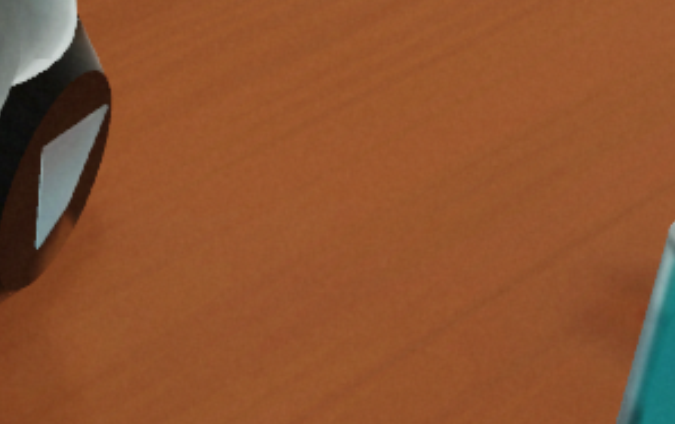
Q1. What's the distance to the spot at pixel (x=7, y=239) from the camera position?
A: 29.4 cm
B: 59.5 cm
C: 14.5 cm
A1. B

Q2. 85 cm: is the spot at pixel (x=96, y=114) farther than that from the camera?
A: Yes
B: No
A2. B

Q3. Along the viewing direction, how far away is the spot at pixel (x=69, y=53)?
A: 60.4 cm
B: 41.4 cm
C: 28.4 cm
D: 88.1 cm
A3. A

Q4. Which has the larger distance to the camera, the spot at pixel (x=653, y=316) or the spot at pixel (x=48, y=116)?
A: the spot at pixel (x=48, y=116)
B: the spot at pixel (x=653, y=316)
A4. A

